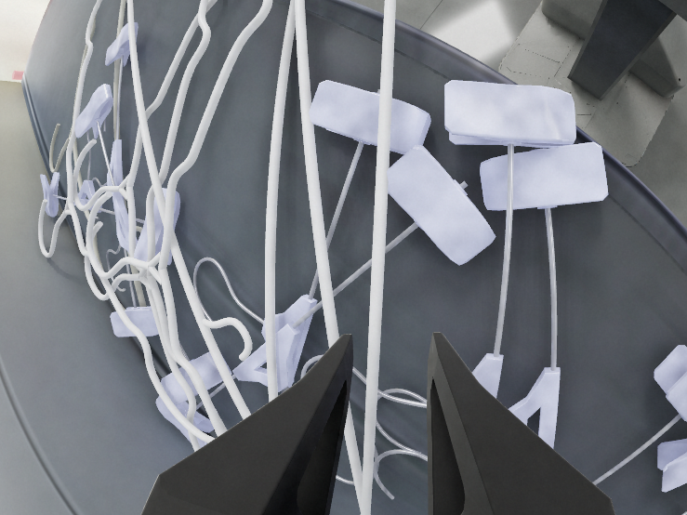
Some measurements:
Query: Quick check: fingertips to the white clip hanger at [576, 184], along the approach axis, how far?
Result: 3.1 cm
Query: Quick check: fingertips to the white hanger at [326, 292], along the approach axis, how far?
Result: 3.4 cm
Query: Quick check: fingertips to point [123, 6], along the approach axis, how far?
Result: 21.7 cm
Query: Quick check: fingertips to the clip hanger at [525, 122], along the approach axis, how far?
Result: 4.3 cm
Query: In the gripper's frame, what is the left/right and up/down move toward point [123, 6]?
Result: 28.4 cm to the left, 19.3 cm up
